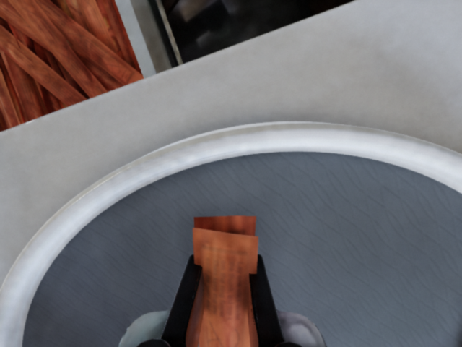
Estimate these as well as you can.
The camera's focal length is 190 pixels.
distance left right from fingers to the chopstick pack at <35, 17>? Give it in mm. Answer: left 229 millimeters
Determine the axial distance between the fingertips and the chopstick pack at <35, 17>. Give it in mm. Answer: 184 millimeters
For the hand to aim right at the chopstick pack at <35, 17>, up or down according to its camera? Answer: up
